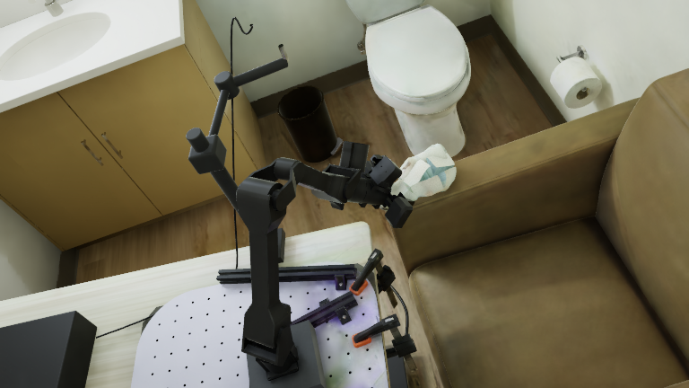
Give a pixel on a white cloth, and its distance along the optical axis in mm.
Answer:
[417, 180], 1369 mm

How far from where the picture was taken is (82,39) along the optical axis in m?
2.265

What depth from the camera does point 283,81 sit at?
2.781 meters

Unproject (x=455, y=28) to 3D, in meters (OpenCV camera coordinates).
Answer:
(0.412, -0.616, 2.190)

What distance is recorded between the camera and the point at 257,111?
2.878 metres

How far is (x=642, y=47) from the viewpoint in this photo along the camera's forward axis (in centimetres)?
150.4

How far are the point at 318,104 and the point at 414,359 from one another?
1.185 metres

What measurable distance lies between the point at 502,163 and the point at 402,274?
2.685 feet

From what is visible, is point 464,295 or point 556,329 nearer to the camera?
point 556,329

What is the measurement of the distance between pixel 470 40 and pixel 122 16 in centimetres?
158.4

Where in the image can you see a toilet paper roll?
(569, 90)

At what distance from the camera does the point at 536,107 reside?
2.466 meters

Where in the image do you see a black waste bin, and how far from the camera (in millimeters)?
[298,117], 2614 millimeters

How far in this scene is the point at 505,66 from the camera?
2.662 meters

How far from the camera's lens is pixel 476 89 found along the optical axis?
2.623 metres

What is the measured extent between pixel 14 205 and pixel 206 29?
1027 millimetres

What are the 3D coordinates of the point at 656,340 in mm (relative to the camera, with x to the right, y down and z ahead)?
(710, 334, 1340)

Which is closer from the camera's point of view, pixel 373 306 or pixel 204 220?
pixel 373 306

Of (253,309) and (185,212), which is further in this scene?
(185,212)

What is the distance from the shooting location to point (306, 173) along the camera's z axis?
107.8 centimetres
